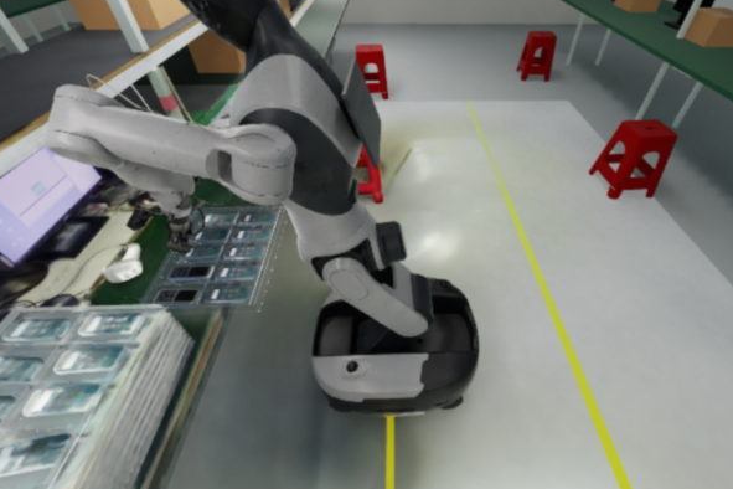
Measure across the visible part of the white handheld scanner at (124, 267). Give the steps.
Actual size ≈ 12.3 cm
Opposite edges: (111, 281), (140, 252)
Size in pixels = √((140 − 111)² + (281 − 252)²) = 41 px
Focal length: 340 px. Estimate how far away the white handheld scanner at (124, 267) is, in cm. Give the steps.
Depth = focal length × actual size ÷ size in pixels = 340 × 12.3 ÷ 41 = 102.0 cm
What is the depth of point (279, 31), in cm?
67.9
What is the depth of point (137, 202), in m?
1.327
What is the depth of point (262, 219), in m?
1.255
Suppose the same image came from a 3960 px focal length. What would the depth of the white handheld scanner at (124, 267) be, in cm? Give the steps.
Depth = focal length × actual size ÷ size in pixels = 3960 × 12.3 ÷ 41 = 1188.0 cm
